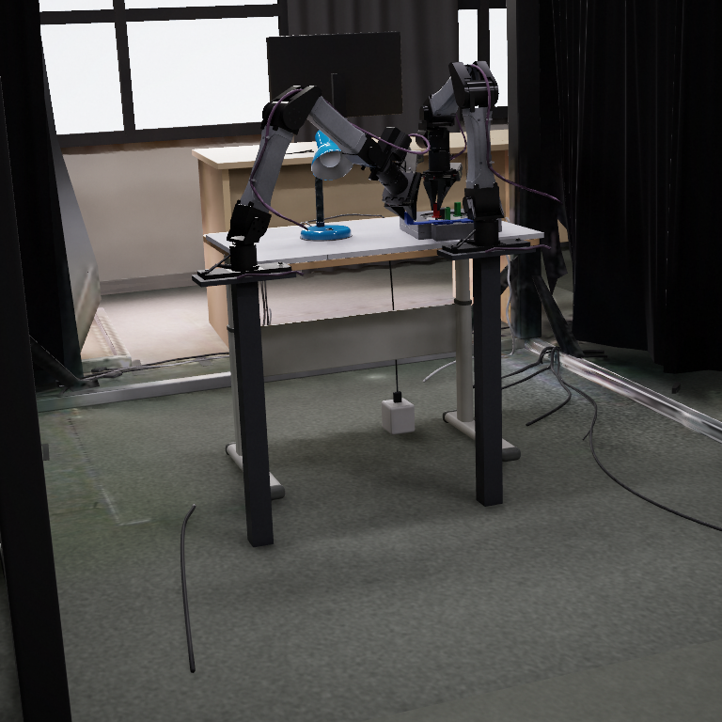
Input: Identify whichever of pixel <639, 680> and pixel <716, 50> lies farther from the camera. Use a full sentence.
Output: Measured from the camera, the farther of pixel <639, 680> and pixel <716, 50> is pixel <716, 50>.
Input: Identify whichever of pixel <34, 654> and pixel <476, 384> lies farther from the camera. Use a full sentence.
Output: Measured from the camera, the farther of pixel <34, 654> and pixel <476, 384> is pixel <476, 384>.
Input: Identify whichever of pixel <54, 178> and the blue desk lamp seen at <332, 161> lies farther from the camera. Use a full sentence.
Output: Measured from the camera, the farther of pixel <54, 178> and the blue desk lamp seen at <332, 161> is pixel <54, 178>.
Input: Identify whichever of pixel <634, 680> and pixel <39, 337> lies farther from the camera. Use a full sentence.
Output: Measured from the camera, the farther of pixel <634, 680> and pixel <39, 337> is pixel <39, 337>.
Input: How long would a straight line from the blue desk lamp seen at <332, 161> to pixel <39, 337> be, in metres? Use a full sentence.
Output: Measured point to point, the blue desk lamp seen at <332, 161> and pixel <39, 337> are 1.5 m apart.
